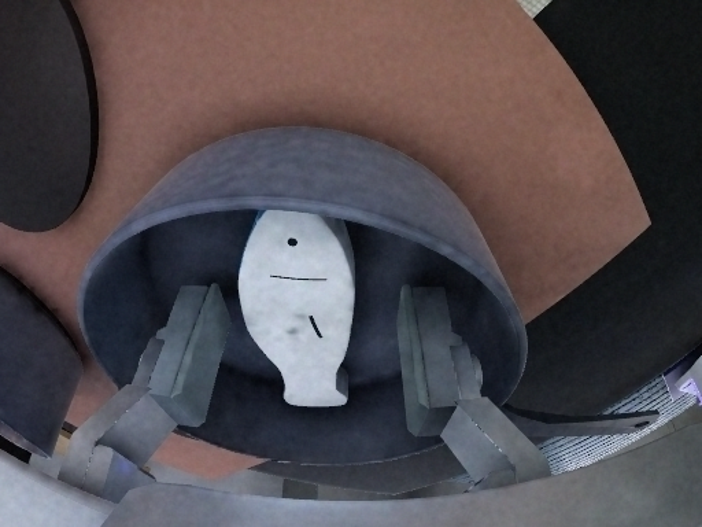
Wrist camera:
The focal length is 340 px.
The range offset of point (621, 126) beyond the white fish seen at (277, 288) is 2.4 cm.
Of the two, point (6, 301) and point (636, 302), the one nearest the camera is point (6, 301).
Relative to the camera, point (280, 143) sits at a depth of 6.1 cm.
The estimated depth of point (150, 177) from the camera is 8.5 cm.
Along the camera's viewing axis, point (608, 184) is 8.5 cm out.
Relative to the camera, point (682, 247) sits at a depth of 15.3 cm.
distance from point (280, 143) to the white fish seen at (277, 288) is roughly 3.9 cm
